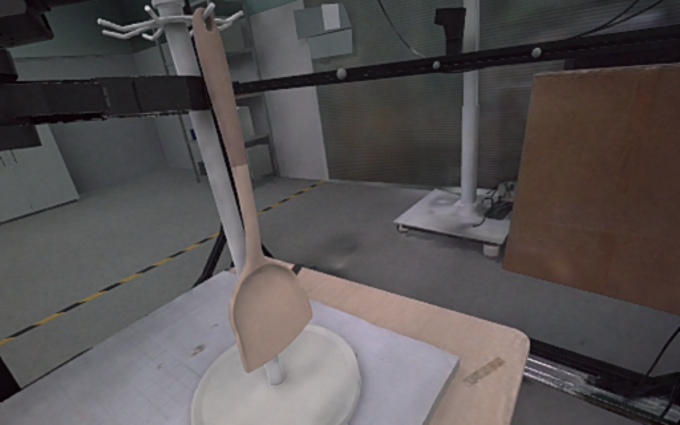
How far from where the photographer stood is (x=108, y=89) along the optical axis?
230mm

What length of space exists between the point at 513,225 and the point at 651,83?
0.726 meters

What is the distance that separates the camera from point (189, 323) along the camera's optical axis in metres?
0.586

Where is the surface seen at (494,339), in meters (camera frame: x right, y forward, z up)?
(0.222, 0.495, -0.182)

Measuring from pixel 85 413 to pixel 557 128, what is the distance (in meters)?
1.726

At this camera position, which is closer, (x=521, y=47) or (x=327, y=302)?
(x=327, y=302)

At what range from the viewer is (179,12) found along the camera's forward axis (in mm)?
283

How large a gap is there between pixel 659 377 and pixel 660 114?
90.4 cm

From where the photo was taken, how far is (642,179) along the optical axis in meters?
1.305

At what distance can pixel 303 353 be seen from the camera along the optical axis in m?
0.471

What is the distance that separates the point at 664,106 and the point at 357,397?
1.531 m

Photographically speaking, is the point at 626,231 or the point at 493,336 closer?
the point at 493,336

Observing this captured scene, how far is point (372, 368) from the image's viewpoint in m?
0.450

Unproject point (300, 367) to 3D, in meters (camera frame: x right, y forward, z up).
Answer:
(-0.051, 0.450, -0.202)

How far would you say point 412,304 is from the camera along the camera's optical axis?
589 mm

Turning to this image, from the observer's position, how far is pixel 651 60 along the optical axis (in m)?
1.410

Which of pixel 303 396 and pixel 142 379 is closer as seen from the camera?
pixel 303 396

